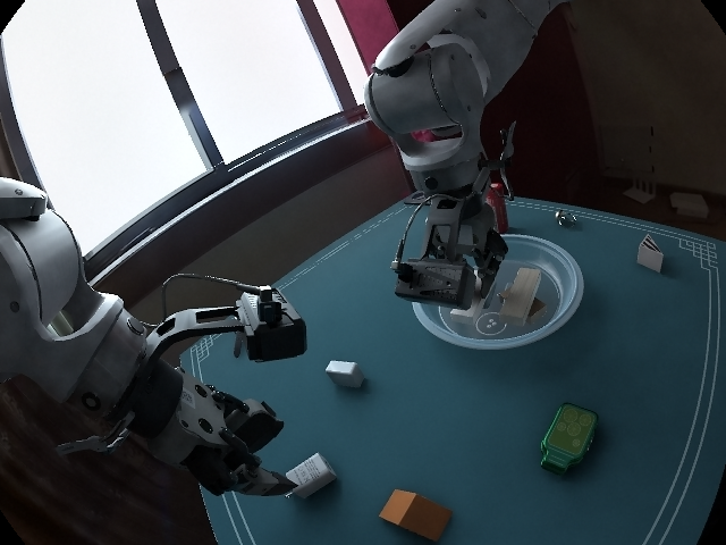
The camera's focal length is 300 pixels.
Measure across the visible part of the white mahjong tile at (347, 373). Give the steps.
Actual size ≈ 4.7 cm
Edges: (325, 372), (363, 375)
Apparent size = √((363 − 325)² + (375 − 372)²) = 38 px
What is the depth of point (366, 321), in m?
0.440
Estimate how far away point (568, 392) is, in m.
0.232
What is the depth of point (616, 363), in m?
0.225
